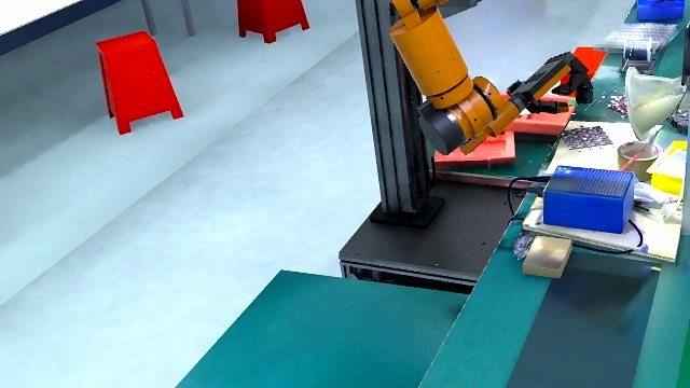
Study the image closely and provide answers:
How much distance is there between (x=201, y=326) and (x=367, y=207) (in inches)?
36.31

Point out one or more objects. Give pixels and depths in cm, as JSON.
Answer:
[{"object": "dark grey mat", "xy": [582, 306], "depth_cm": 137.4}, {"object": "blue soldering station", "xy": [588, 186], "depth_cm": 153.4}, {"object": "dark square panel", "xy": [598, 132], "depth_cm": 194.6}]

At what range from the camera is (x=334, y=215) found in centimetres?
336.5

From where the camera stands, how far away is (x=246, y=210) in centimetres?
350.4

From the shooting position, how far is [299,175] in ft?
12.27

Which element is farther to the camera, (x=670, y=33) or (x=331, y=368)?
(x=670, y=33)

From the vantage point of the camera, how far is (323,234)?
127.49 inches

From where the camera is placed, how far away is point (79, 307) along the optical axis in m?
3.01

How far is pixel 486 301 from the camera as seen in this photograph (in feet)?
4.69

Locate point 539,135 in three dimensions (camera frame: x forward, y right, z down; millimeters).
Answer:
(2756, 666, -201)

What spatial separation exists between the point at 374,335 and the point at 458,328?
1.967 ft

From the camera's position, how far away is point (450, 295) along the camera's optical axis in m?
2.05

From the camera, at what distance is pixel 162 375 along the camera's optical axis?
259.7 cm

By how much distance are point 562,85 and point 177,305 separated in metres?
1.65

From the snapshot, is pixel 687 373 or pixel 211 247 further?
pixel 211 247

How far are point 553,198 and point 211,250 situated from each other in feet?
6.42

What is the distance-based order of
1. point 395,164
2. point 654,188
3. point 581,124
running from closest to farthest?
point 654,188, point 581,124, point 395,164

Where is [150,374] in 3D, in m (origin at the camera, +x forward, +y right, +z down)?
(2.610, -0.631, 0.585)
